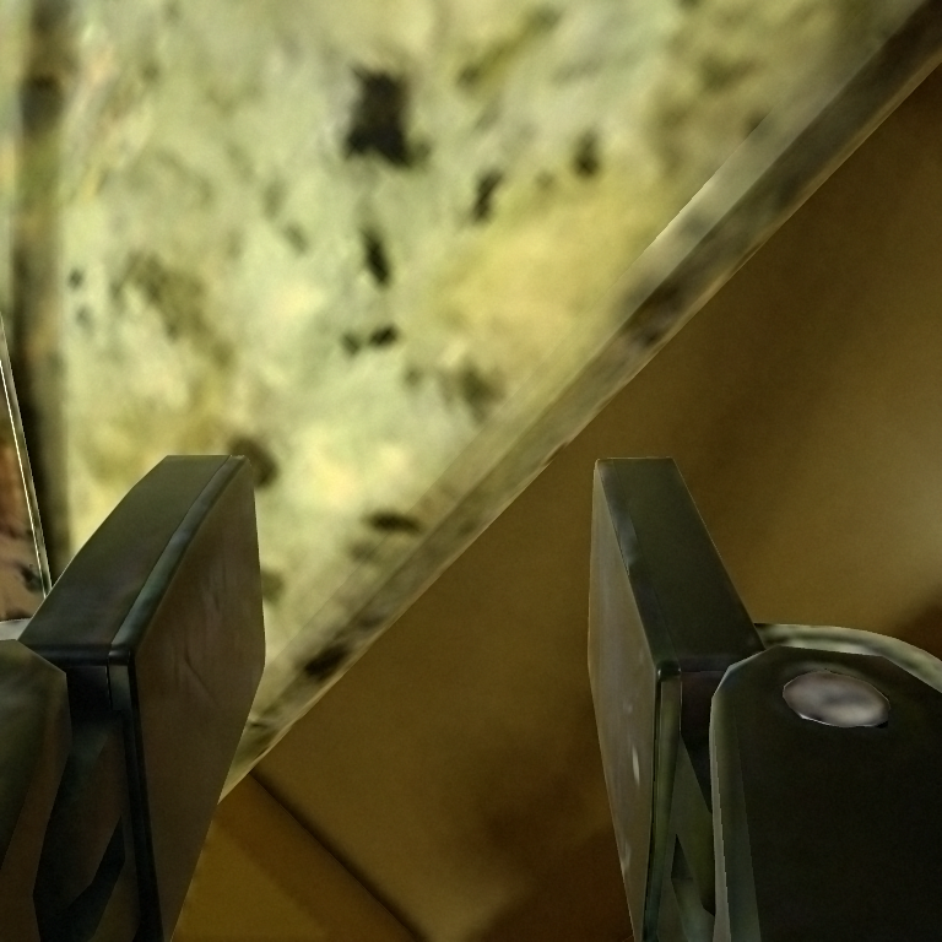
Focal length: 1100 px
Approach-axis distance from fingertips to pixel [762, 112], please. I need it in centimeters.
4.1 centimeters

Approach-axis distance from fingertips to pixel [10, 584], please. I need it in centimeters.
8.3 centimeters

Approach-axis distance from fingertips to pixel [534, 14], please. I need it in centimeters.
5.1 centimeters

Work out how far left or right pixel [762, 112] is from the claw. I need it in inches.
Right 1.5 inches

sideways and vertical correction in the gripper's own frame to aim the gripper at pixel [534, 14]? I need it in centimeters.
Right 1.2 centimeters / up 4.8 centimeters

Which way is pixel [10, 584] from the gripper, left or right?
Left

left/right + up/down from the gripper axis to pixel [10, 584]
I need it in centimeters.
Left 7.7 centimeters / down 4.3 centimeters

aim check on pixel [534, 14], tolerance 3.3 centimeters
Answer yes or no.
No

